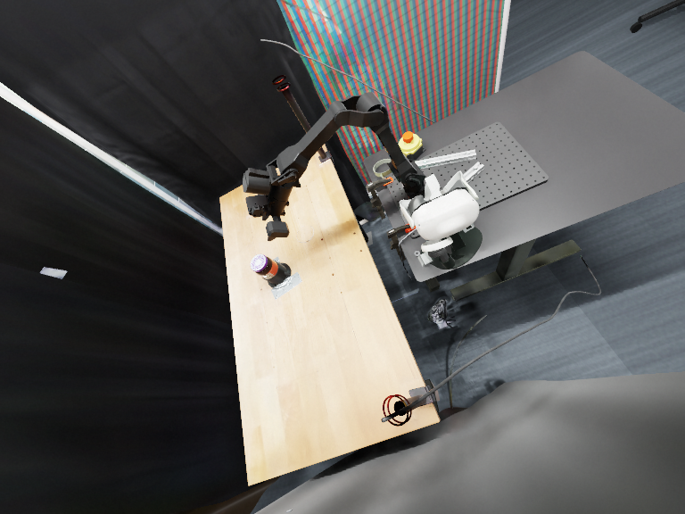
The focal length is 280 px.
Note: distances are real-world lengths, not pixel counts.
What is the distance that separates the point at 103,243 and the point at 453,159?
4.309 ft

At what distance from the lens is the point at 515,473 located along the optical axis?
0.274m

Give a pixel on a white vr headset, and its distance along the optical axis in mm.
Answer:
(449, 218), 719 mm

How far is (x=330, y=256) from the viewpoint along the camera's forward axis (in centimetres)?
103.9

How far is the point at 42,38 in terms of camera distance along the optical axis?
865 mm

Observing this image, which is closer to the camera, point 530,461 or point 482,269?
point 530,461

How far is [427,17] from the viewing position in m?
1.254

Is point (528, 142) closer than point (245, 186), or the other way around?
point (245, 186)

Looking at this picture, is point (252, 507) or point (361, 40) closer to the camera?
point (361, 40)

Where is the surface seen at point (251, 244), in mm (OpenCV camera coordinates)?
(-396, -52, 1209)

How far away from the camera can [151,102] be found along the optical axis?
3.478 feet

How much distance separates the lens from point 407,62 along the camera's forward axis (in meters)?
1.389

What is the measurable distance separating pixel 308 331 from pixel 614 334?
4.797 ft

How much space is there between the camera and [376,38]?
1264 millimetres

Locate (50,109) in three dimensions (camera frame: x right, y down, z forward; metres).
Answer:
(-1.090, -0.551, 1.042)

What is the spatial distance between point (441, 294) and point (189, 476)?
1.430 metres

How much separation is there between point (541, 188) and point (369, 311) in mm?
667

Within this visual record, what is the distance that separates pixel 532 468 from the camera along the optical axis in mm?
261
